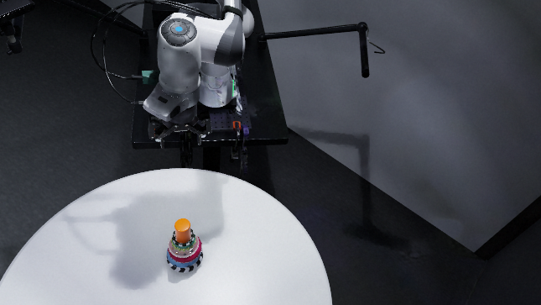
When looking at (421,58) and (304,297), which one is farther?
(421,58)

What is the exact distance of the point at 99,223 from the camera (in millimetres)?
1222

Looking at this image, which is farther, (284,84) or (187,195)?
(284,84)

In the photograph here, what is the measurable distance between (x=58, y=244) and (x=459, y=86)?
1924 millimetres

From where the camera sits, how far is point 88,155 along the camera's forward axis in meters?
2.708

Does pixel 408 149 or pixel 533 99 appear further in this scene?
pixel 408 149

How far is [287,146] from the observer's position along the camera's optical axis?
2988mm

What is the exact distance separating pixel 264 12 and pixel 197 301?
2.042 m

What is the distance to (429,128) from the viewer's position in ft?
7.497

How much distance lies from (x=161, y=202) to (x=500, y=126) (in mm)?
1731

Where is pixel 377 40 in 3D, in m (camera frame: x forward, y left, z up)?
(2.205, -0.602, 0.629)

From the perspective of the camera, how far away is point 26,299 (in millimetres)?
1059

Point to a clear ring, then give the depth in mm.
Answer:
(188,253), 1088 mm

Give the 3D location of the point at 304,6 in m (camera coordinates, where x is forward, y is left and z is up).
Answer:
(2.399, -0.211, 0.886)

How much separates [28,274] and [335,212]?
1.896m

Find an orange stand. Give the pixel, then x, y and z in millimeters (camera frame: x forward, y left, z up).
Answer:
(179, 228), at (1034, 234, -196)

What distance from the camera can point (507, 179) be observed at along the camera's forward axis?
2.138 metres

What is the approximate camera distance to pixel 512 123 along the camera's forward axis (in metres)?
1.955

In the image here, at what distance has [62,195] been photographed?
8.155 ft
